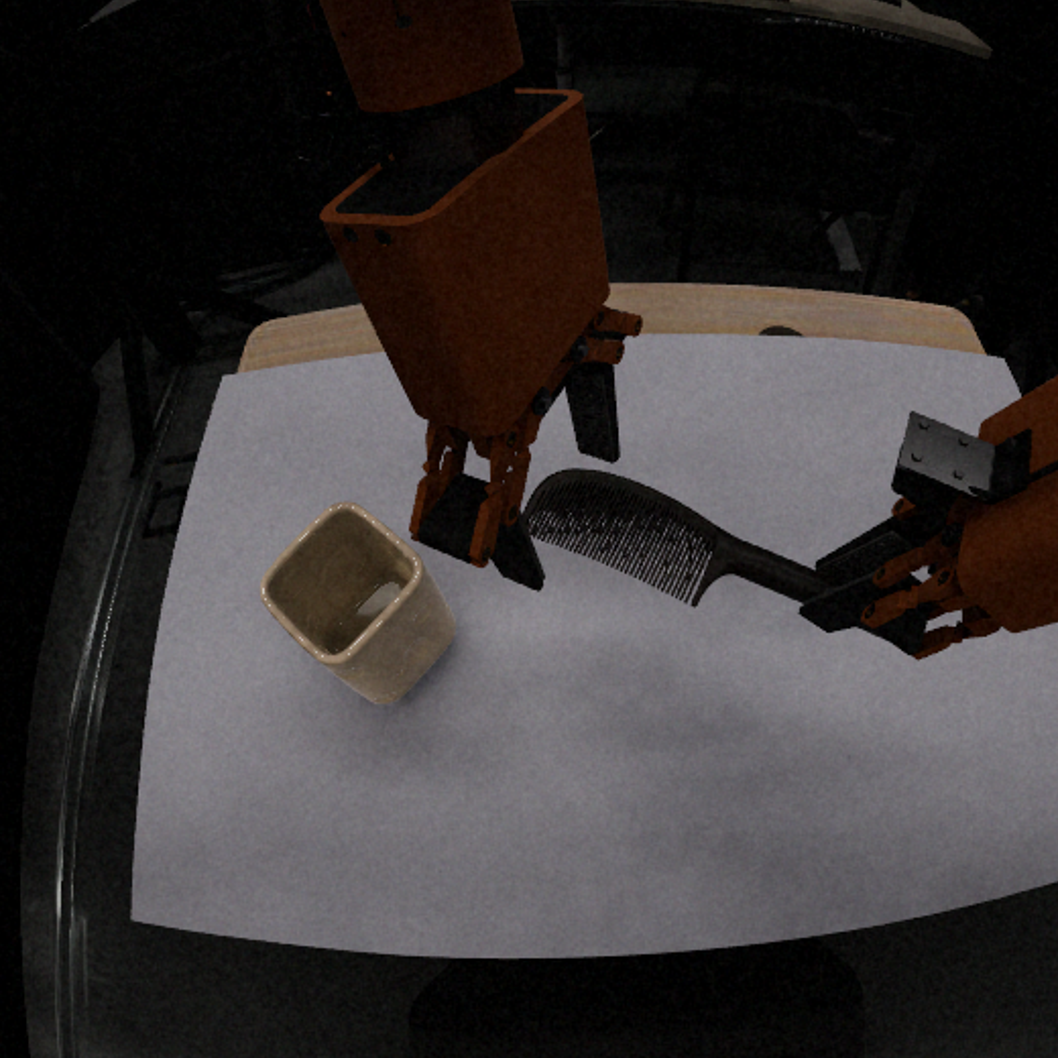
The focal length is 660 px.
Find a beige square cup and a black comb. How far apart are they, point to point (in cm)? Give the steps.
Beige square cup: pixel (334, 599), depth ≈ 43.3 cm
Black comb: pixel (566, 499), depth ≈ 35.1 cm
Difference across the image ≈ 16.9 cm
Depth difference = 43.3 − 35.1 = 8.2 cm
Distance = √(difference across the image² + depth difference²) = √(16.9² + 8.2²) = 18.8 cm
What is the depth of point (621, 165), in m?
1.616
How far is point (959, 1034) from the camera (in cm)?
84.9
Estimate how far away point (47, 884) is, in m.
0.973
